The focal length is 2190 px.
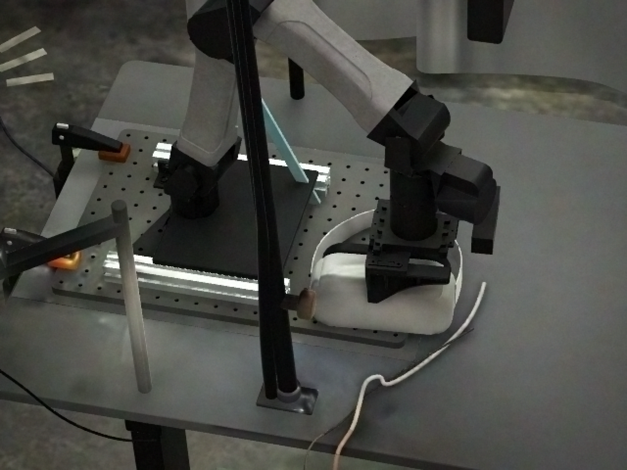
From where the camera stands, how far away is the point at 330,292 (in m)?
2.644

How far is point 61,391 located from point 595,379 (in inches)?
25.35

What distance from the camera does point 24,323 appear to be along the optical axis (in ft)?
8.944

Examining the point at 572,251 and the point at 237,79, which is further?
the point at 572,251

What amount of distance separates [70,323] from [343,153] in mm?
454

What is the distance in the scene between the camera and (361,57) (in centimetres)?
246.0

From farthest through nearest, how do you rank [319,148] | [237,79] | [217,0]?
1. [319,148]
2. [217,0]
3. [237,79]

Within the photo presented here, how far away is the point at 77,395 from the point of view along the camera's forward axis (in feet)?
8.659

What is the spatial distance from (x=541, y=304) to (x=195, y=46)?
0.547 metres

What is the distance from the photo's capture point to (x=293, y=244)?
2744 mm

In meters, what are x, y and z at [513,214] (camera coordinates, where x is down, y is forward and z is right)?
(-0.026, 2.828, 0.259)

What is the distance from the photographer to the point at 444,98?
446.3 cm

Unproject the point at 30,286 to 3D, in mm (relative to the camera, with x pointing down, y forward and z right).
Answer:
(65, 2769, -358)

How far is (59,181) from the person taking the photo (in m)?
2.968

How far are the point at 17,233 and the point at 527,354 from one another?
660 mm

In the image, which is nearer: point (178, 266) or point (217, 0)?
point (217, 0)

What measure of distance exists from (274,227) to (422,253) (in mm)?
233

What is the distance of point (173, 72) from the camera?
3.053 m

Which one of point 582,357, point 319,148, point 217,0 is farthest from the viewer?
point 319,148

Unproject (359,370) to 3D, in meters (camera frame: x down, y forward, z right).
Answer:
(0.164, 2.649, 0.055)

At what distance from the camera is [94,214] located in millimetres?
2840

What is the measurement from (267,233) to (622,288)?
542mm

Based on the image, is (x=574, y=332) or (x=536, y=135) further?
(x=536, y=135)
